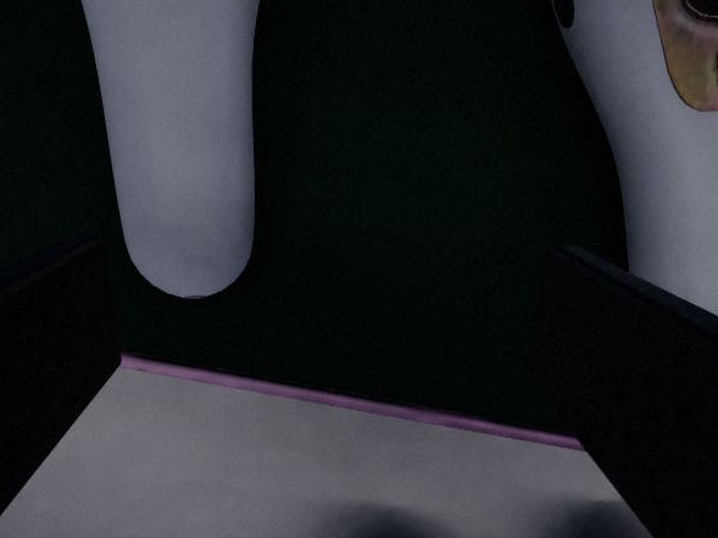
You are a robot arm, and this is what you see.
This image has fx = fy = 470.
Up or down, and how much, to bring the fingers in line with the surface at (552, 147) in the wrist camera picture?
2.1 cm up
Robot: what's my move to the surface at (65, 203) in my own frame, on all axes?
9.5 cm to the left, 0.4 cm up, 9.1 cm forward
What's the horizontal offset of the surface at (115, 231) from the tool tip in this view?
7.7 cm to the left
In gripper-forward terms, how far away is the surface at (115, 231) from the tips?
roughly 8.9 cm
How far is the surface at (552, 147) in front of your fingers, counting only the gripper's forward direction?
roughly 12.7 cm
